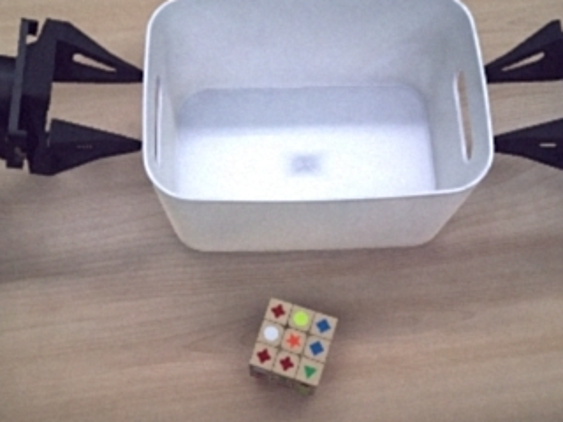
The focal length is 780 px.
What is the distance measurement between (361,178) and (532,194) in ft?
0.526

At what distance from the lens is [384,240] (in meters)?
0.670

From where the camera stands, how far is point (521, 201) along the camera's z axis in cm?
72.6

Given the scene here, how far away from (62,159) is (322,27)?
249 millimetres

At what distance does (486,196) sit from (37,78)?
1.354 feet

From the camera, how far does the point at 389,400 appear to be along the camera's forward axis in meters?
0.657

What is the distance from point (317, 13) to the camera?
0.654 m

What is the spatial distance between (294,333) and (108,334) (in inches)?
6.67

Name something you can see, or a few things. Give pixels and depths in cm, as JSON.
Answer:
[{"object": "white plastic bin", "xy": [382, 139], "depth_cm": 73.8}, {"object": "wooden puzzle cube", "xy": [287, 349], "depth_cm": 61.3}]

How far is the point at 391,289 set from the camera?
69.2 cm

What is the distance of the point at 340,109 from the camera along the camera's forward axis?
0.748 m

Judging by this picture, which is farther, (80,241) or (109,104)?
(109,104)

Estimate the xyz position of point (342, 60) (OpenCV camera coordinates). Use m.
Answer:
(0.056, -0.140, 0.720)

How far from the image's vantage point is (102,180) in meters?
0.722

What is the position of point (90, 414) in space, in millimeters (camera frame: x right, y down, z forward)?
(-160, 170, 646)

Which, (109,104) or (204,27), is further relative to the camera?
(109,104)

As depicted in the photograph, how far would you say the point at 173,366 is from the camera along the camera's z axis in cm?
66.2
